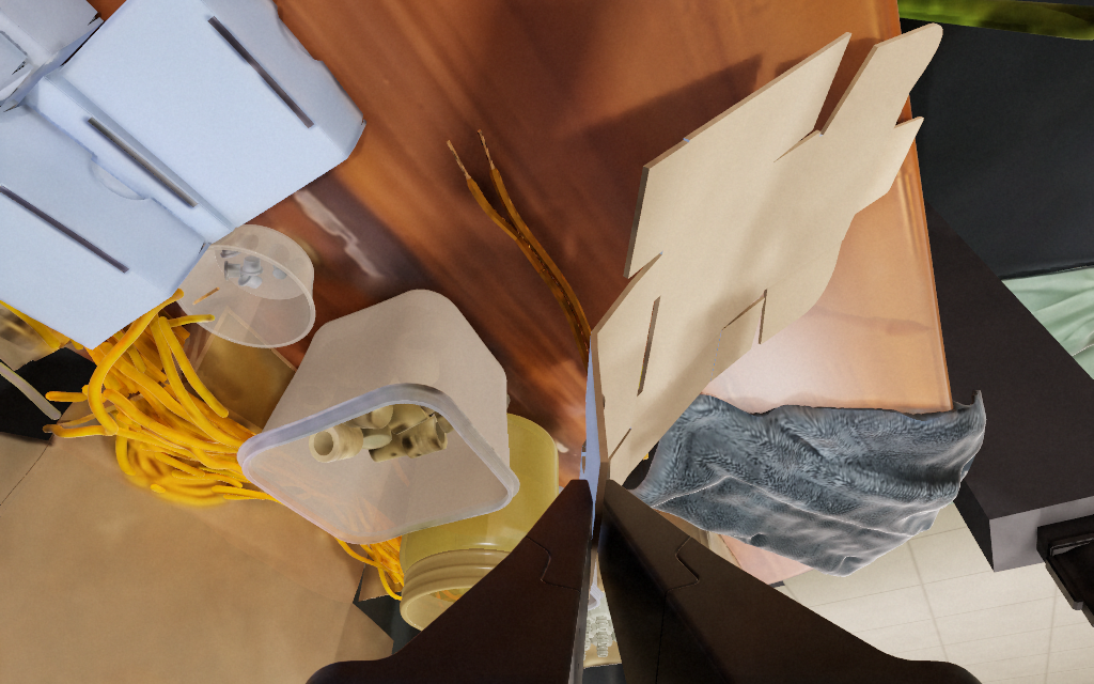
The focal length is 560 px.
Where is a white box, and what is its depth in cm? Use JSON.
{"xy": [192, 73], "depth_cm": 19.1}
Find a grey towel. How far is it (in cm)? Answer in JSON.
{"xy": [776, 462], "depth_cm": 38.3}
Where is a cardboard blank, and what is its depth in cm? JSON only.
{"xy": [704, 192], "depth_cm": 14.0}
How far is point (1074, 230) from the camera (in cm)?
89.0
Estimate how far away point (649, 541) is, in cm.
9.2
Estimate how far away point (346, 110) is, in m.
0.223
